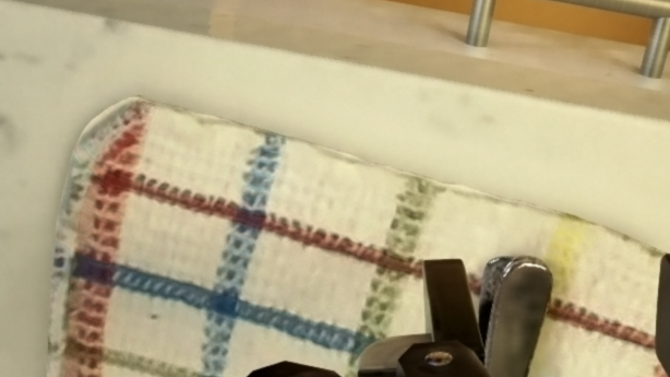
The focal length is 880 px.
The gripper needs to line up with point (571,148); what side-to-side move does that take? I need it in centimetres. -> Approximately 1.8 centimetres to the right.
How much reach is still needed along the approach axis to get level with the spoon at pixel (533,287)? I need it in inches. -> Roughly 2.8 inches ahead of the tips.
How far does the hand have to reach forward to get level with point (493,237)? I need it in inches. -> 3.2 inches more.
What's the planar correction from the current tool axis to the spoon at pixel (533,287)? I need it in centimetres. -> Move 0.8 centimetres to the right and 3.0 centimetres down.
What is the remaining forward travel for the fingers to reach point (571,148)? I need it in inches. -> Something like 3.1 inches.
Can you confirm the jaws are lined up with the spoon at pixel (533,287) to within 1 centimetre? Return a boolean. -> False
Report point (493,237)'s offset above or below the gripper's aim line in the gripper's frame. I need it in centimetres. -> The TCP, moving up or down in the gripper's own frame to center on point (493,237), needs to go 1.8 centimetres down.
